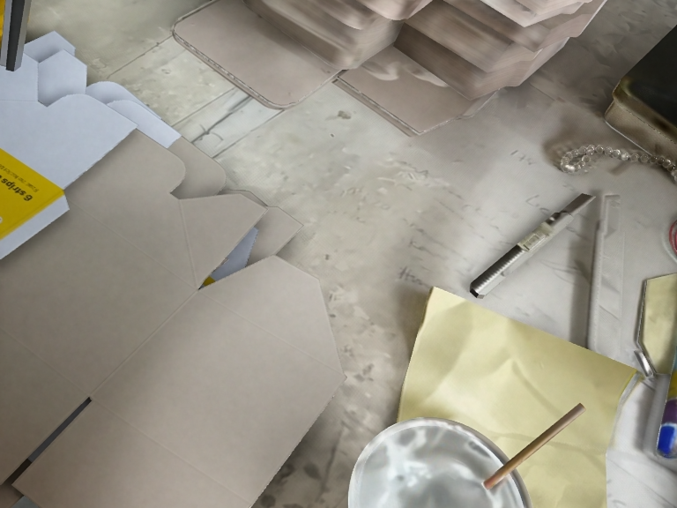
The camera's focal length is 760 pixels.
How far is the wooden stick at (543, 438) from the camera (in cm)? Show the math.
Actual size ≈ 4.9 cm
Opposite edges: (483, 487), (583, 406)
Apparent size = √((583 − 483)² + (487 − 406)²) = 129 px
Depth = focal length × actual size ÷ apparent size = 760 × 4.9 ÷ 129 = 28.9 cm
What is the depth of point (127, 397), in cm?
32.6
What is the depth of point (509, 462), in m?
0.290
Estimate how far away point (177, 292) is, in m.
0.365
